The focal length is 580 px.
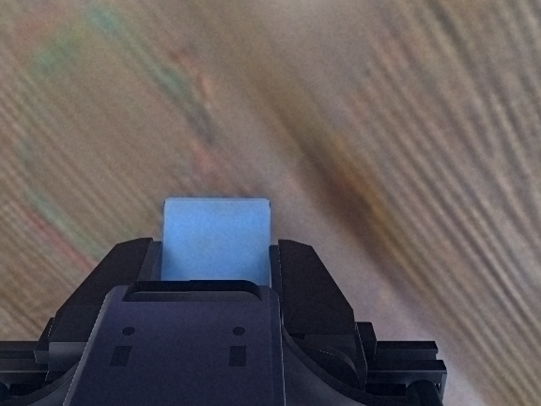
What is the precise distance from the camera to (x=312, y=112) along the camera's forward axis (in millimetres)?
181

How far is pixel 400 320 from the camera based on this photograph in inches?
8.61

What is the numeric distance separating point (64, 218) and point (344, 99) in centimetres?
10.4

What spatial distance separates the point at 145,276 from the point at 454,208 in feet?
0.36

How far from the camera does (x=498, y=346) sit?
0.22 meters

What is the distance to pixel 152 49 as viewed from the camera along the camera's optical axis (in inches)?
6.77

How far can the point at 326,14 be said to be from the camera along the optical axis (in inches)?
6.59

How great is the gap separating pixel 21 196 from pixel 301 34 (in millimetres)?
109

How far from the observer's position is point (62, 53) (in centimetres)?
17.3

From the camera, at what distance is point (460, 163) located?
18.9 centimetres

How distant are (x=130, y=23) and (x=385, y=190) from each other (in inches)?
3.80

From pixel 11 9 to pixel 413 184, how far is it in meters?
0.14

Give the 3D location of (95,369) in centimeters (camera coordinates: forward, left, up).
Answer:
(7.6, 2.3, -2.2)

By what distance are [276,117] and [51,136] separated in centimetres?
7.3

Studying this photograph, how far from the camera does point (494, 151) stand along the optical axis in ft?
0.61

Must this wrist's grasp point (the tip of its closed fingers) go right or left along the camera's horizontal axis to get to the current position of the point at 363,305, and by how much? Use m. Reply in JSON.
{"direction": "right", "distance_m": 0.050}

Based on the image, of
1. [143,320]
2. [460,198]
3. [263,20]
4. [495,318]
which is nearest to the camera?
[143,320]

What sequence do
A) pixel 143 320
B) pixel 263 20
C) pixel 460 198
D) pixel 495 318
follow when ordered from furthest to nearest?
pixel 495 318 > pixel 460 198 > pixel 263 20 > pixel 143 320

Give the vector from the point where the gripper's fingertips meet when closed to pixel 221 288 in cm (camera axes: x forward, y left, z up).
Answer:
(-7.5, -0.7, 0.6)

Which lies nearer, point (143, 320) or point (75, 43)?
point (143, 320)

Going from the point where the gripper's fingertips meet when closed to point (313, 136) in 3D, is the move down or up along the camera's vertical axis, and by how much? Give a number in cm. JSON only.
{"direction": "up", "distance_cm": 4.1}

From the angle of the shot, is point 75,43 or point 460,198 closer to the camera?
point 75,43

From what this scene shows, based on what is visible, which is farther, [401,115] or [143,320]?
[401,115]

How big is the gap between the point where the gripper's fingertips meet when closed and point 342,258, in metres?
0.06

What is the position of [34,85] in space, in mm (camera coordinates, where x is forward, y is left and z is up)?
(177, 73, 36)

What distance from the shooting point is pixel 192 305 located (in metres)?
0.09

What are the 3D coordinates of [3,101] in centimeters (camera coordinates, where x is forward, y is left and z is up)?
(18.0, 8.4, 3.2)
